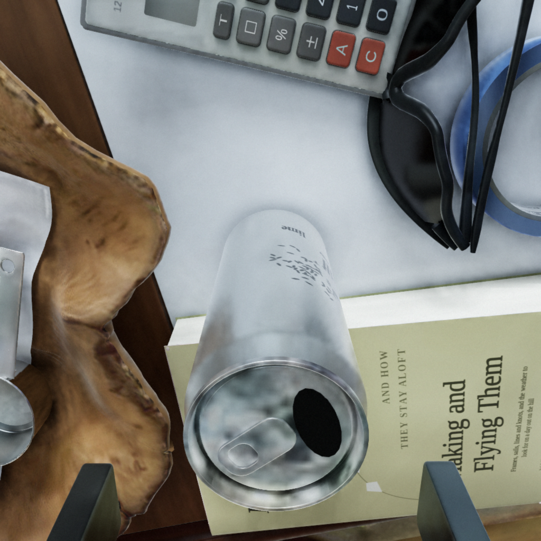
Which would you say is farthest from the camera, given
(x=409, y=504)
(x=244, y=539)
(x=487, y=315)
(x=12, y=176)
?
(x=244, y=539)

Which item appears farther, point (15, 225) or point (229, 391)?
point (15, 225)

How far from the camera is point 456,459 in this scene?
30.1 cm

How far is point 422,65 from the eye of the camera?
0.750 ft

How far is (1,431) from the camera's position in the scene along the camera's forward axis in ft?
0.999

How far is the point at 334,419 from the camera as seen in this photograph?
15.0cm

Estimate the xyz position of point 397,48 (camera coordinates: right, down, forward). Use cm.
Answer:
(5.9, -10.3, 24.5)

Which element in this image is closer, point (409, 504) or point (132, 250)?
point (132, 250)

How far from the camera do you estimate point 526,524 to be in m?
0.915

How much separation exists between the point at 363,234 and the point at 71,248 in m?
0.152

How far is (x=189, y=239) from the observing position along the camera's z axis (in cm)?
29.1

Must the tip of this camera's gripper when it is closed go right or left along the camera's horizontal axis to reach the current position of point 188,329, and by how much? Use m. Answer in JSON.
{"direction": "left", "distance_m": 0.045}

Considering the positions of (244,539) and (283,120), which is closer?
(283,120)

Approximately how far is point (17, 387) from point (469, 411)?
23.8cm

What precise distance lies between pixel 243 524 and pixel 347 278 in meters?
0.166

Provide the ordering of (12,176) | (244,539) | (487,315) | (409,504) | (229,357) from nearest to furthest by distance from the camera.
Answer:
1. (229,357)
2. (12,176)
3. (487,315)
4. (409,504)
5. (244,539)

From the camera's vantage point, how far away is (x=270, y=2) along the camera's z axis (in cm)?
23.5

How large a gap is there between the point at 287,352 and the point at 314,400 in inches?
0.63

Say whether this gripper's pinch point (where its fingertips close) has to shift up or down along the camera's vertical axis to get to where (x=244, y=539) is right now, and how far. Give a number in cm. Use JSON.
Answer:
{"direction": "down", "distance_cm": 12.8}

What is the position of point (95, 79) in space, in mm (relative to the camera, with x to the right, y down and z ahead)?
(-86, -94, 261)

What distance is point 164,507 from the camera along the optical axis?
0.362 metres

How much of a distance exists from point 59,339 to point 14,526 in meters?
0.125

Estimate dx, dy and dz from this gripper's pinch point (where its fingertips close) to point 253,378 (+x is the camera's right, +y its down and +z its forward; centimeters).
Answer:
(-0.4, -2.4, 0.1)

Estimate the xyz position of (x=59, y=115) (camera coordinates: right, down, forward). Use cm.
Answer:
(-10.6, -7.8, 26.7)

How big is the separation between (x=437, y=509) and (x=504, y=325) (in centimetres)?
16.1

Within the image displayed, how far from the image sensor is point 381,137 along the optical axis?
259 mm

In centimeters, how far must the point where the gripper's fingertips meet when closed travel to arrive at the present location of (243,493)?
2.2
